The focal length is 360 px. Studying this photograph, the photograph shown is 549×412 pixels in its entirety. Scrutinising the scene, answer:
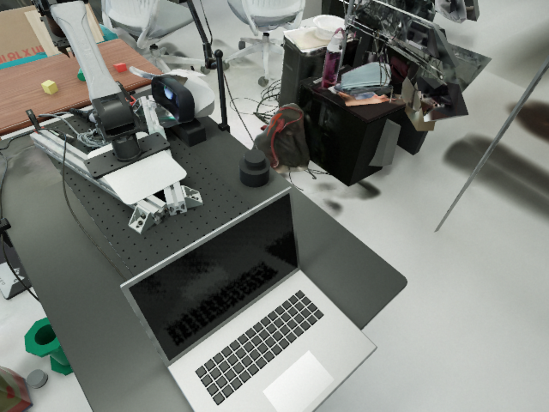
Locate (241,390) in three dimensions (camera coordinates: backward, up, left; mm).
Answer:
(-586, -303, 54)

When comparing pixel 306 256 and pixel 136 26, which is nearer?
pixel 306 256

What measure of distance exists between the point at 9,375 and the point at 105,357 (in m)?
0.85

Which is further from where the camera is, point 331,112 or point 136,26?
point 136,26

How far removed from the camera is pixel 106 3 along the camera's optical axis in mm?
2147

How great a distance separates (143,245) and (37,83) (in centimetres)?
80.0

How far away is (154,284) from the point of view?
512mm

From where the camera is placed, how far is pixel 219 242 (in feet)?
1.83

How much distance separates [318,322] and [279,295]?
0.297 feet

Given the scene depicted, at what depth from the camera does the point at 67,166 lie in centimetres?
91.7

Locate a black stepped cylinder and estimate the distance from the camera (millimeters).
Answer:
(249, 172), 881 millimeters

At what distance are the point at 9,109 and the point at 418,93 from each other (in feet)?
5.26

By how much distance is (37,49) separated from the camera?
4.265 feet

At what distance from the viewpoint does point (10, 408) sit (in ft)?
3.72

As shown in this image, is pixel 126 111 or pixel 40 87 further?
pixel 40 87

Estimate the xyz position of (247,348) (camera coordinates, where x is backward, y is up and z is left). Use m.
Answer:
(-0.629, -0.252, 0.048)

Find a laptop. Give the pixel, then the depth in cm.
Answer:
(222, 326), 65.4 cm

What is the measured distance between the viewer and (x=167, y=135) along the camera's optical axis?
40.20 inches

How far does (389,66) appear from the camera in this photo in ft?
6.24
